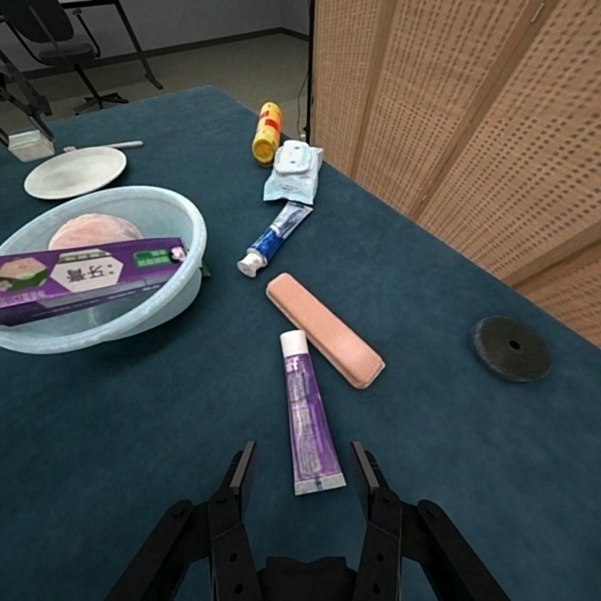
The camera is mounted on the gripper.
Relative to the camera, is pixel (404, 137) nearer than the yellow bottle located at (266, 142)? no
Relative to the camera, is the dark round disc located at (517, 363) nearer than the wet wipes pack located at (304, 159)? yes
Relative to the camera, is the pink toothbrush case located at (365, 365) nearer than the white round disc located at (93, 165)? yes
